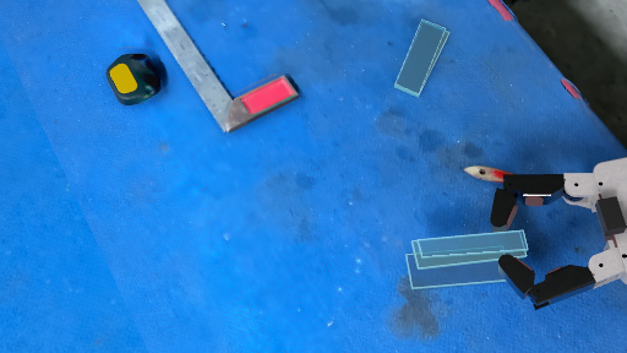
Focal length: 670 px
Operator: Would the spot at (x=287, y=325) be farther from the viewpoint than the spot at (x=383, y=131)?
Options: No | Yes
Robot: No
Operator: Estimate the distance between the camera and the red handled brush at (x=495, y=174).
Options: 99.1 centimeters | 49.4 centimeters
Robot: 99.1 centimeters
Operator: dist the red handled brush at (x=495, y=174) to the spot at (x=383, y=131)?
Options: 17.6 centimeters | 8.2 centimeters | 12.1 centimeters | 5.6 centimeters
Robot: 17.6 centimeters
Operator: Check if the spot at (x=120, y=71) is closer to camera than the spot at (x=41, y=329).
Options: Yes | No
Robot: No
Operator: Straight-line distance, the spot at (x=287, y=325) to the spot at (x=540, y=325)?
Options: 8.4 centimeters | 34.1 centimeters | 4.2 centimeters | 16.9 centimeters
Robot: 34.1 centimeters
Operator: I'd like the distance from the camera to the spot at (x=413, y=36).
Options: 23.1 centimeters | 50.5 centimeters | 110.3 centimeters
Robot: 110.3 centimeters
Operator: Depth estimate for the spot at (x=540, y=325), please.
Options: 90.3 centimeters | 180.0 centimeters | 359.1 centimeters
Robot: 90.3 centimeters
Operator: Quick check: how far is the spot at (x=413, y=36) from the spot at (x=41, y=329)?
Options: 24.4 centimeters | 70.9 centimeters | 41.6 centimeters | 121.0 centimeters
Robot: 70.9 centimeters
